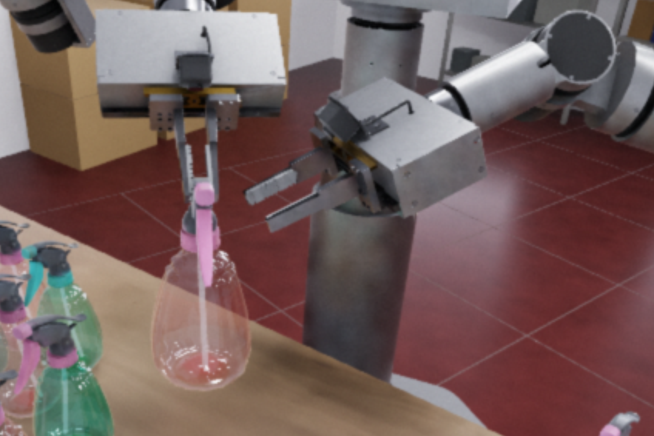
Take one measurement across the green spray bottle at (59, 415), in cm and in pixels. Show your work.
Real size ≈ 8.2 cm
Edges: (32, 420), (109, 408)
Size in pixels = sqrt((109 - 32)^2 + (420 - 408)^2) = 78 px
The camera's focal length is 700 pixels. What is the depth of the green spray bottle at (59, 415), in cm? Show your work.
Depth = focal length * real size / size in pixels = 700 * 8.2 / 78 = 73.6 cm
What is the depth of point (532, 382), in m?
2.180
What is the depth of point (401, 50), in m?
0.887
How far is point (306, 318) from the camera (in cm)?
113.5
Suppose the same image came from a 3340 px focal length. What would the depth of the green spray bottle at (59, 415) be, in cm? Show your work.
Depth = focal length * real size / size in pixels = 3340 * 8.2 / 78 = 351.1 cm
